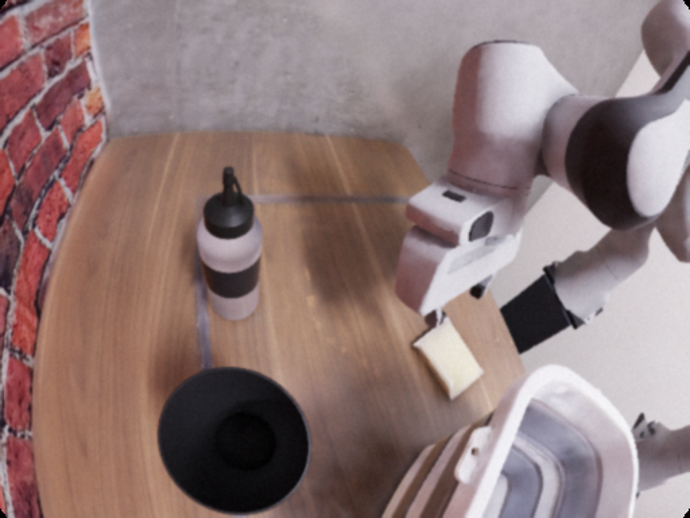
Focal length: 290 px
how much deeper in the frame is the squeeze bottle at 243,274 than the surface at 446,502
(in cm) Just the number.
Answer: 12.0
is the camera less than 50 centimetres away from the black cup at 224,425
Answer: yes
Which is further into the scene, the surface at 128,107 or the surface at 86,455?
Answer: surface at 128,107
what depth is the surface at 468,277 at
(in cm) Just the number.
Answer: 27.8
